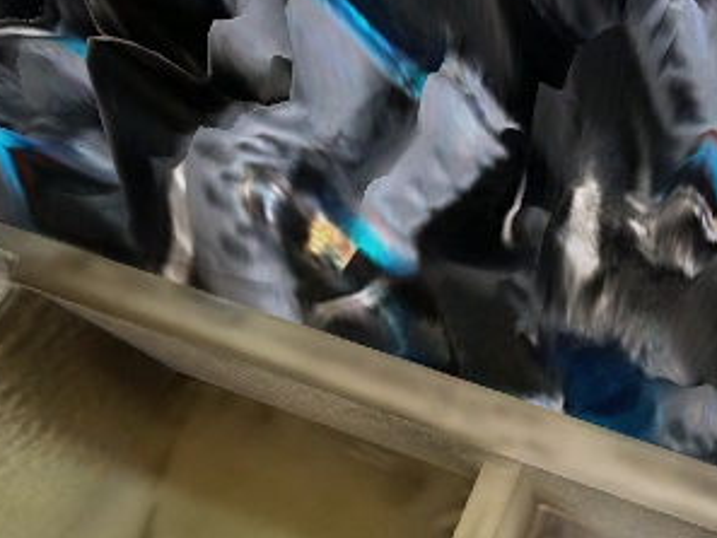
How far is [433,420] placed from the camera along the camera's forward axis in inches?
3.07

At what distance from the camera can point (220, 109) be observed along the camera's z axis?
0.10 metres

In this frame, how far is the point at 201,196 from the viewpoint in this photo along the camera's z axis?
9.6cm

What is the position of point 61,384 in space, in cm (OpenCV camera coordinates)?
(-4.2, 2.0, 11.7)

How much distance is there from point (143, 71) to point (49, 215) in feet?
0.10

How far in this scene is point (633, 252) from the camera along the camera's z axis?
3.11 inches

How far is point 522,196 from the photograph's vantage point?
0.318 feet

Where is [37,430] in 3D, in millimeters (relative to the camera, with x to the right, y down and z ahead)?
(-45, 26, 116)

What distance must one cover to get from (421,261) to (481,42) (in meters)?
0.03

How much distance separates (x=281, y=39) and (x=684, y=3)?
0.199ft

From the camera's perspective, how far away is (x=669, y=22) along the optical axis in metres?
0.07

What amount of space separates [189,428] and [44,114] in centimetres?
5.6

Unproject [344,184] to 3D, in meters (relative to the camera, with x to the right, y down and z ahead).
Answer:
(0.000, -0.012, 0.098)

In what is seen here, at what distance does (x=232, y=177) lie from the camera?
0.302 feet

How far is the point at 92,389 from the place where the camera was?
12.2 centimetres

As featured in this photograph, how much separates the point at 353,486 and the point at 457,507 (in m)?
0.02

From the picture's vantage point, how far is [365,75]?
0.307 ft

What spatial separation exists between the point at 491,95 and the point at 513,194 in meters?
0.01
